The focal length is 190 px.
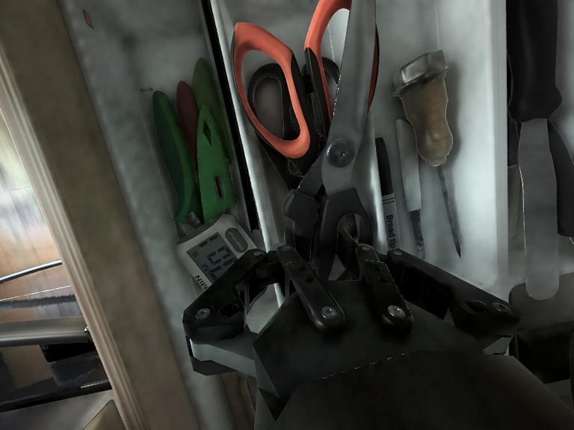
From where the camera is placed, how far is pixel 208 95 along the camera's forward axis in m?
0.16

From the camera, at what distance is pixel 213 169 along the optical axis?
0.554 feet

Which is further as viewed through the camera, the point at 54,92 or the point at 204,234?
the point at 204,234

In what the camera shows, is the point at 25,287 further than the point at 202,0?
Yes

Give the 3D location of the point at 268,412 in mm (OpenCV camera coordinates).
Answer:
(-4, 46, 43)

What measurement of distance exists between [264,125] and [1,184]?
1.49m

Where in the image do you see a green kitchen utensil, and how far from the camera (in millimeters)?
(210, 167), 168 millimeters

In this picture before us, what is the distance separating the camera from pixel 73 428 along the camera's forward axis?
4.77 inches

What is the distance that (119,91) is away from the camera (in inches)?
5.63

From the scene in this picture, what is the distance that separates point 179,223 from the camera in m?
0.18

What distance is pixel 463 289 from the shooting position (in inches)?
3.45

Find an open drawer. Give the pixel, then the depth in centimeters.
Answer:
(66, 179), 10.2 centimeters

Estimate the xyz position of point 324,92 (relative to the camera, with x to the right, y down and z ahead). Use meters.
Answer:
(0.024, -0.078, 0.119)

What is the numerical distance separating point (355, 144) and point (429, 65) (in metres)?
0.09

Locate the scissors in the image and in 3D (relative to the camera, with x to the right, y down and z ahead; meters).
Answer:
(244,42), at (-0.025, -0.099, 0.107)

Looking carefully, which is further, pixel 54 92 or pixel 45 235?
pixel 45 235

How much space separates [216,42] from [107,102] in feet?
0.29

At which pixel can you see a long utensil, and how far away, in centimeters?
(539, 31), 14.1 centimeters

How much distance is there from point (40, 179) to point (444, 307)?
0.22 m

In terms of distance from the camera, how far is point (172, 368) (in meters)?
0.15

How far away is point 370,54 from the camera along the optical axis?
108mm
